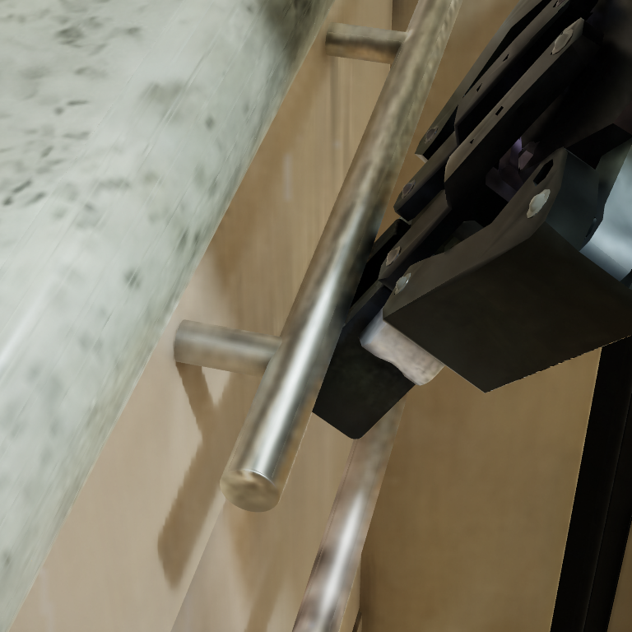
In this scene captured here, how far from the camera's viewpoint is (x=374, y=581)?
2.249 ft

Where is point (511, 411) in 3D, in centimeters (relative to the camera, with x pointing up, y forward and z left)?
(-4.0, 58.7, -8.2)

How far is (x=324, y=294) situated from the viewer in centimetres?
29.9

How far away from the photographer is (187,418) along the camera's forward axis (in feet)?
1.025

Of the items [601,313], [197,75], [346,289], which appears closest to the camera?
[197,75]

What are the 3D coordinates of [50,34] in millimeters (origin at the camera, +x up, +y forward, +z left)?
(44, 216, 41)

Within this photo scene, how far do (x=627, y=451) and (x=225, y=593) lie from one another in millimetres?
318

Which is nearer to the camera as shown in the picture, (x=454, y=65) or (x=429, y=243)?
(x=429, y=243)

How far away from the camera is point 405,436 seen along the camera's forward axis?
614 millimetres

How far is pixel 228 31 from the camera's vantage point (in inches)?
8.79

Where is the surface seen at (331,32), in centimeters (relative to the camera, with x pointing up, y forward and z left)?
(7.8, 38.4, -0.4)

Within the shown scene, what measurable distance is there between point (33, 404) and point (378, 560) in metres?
0.525

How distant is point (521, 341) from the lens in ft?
0.836

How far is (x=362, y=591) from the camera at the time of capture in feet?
2.273

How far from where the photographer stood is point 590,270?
229 millimetres

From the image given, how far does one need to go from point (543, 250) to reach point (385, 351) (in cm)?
7.0

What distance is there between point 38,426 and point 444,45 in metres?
0.247

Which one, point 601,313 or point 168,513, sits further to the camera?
point 168,513

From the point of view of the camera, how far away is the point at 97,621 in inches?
10.79

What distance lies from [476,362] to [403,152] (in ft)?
0.300

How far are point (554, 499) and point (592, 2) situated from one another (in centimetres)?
36.8

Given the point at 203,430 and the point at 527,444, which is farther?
the point at 527,444

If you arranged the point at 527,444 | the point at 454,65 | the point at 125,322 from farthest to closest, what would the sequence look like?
1. the point at 527,444
2. the point at 454,65
3. the point at 125,322
